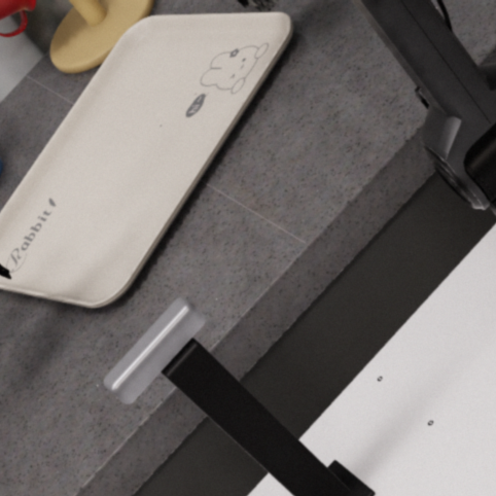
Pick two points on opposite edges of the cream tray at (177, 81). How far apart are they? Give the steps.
True size ≈ 37.5 cm
Opposite edges: (33, 296), (222, 13)
Size in pixels = sqrt((222 - 33)^2 + (296 - 13)^2) = 340 px
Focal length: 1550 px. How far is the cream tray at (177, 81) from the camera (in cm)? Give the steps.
Distance = focal length * true size / size in pixels = 1550 * 37.5 / 340 = 171.0 cm
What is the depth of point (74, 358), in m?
1.496
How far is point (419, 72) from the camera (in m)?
1.166
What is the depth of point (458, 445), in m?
1.274
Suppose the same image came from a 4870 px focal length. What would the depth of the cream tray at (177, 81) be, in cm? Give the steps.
Distance = focal length * true size / size in pixels = 4870 * 37.5 / 340 = 537.1 cm
